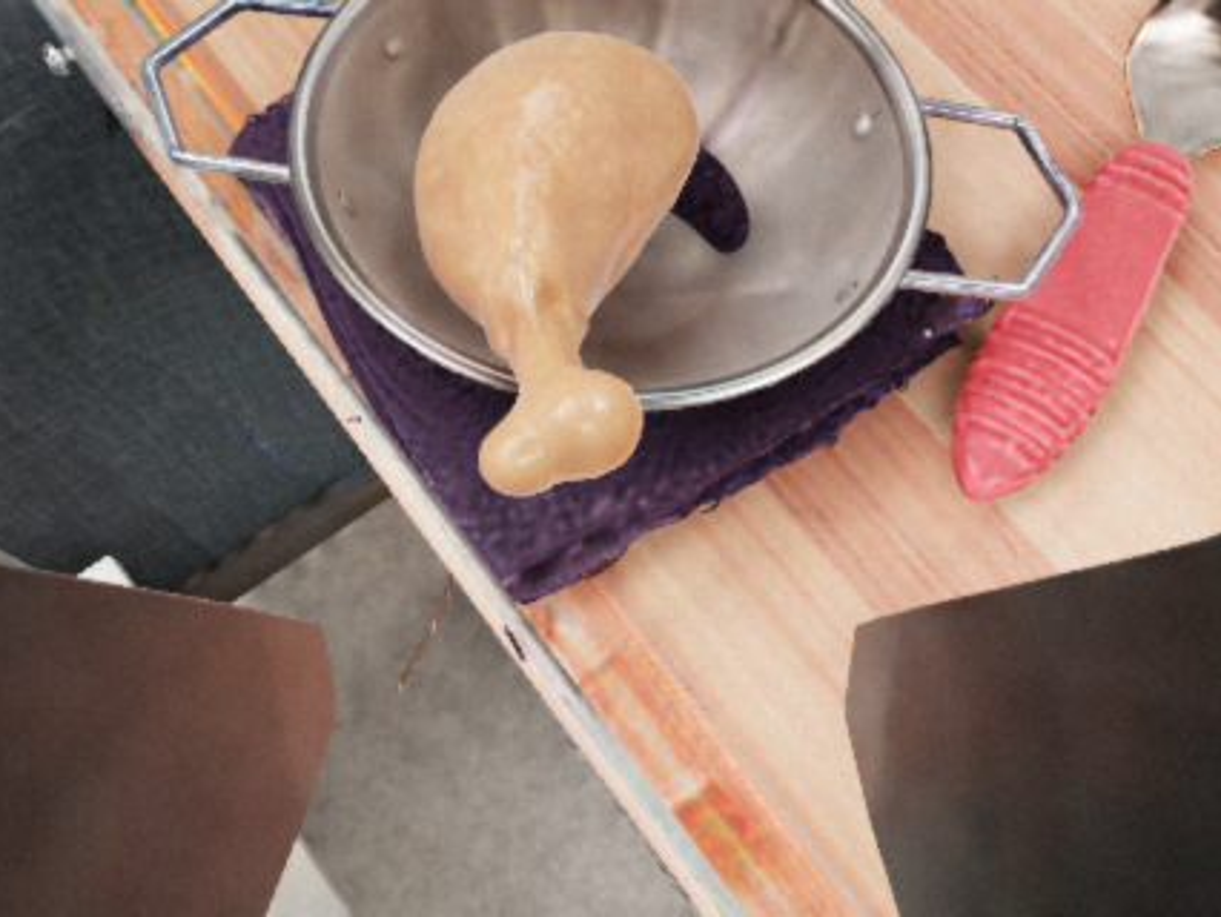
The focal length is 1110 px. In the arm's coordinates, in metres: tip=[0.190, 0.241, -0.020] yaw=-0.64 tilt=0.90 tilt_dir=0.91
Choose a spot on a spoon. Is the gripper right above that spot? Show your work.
Spoon: pixel (1170, 64)
Spot straight below the gripper: (592, 732)
Gap right in the image ≈ 0.121 m
Gap up in the image ≈ 0.142 m
Image right, in the arm's axes = (cos(yaw), sin(yaw)) = (cos(-0.64), sin(-0.64)) = (0.802, -0.597)
Image up, in the arm's axes = (-sin(yaw), cos(yaw)) = (0.597, 0.802)
Move = gap right × image right + gap up × image up = 0.121 × (0.802, -0.597) + 0.142 × (0.597, 0.802) = (0.182, 0.042) m
Goal = tip + move = (0.190, 0.241) + (0.182, 0.042) = (0.372, 0.283) m
Length of the move = √(0.182² + 0.042²) = 0.187 m
Lined up (within 0.02 m)? 0.187 ≥ 0.02, so no
